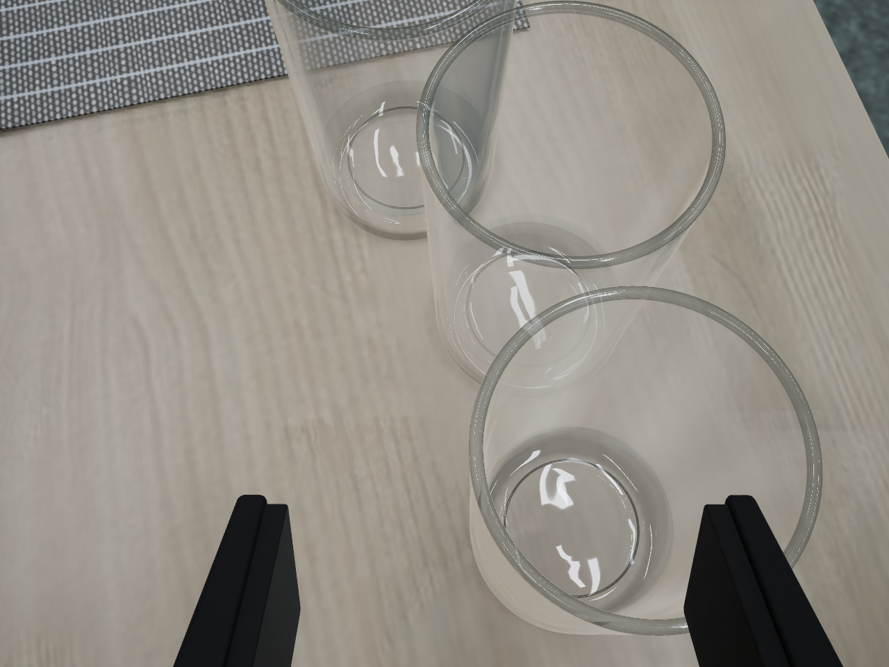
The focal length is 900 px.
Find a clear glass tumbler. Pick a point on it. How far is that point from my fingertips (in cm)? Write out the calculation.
Where the fingertips would meet: pixel (493, 557), depth ≈ 13.3 cm
Clear glass tumbler: pixel (602, 115), depth ≈ 22.3 cm
Forward = object depth − fingertip depth = 22.3 − 13.3 = 9.0 cm
Right of the fingertips ≈ 3.2 cm
Down from the fingertips ≈ -8.7 cm
Straight-line distance = √(forward² + right² + down²) = √(9.0² + 3.2² + (-8.7)²) = 12.9 cm
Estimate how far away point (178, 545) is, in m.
0.263
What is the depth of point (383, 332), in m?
0.286
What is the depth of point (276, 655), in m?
0.119
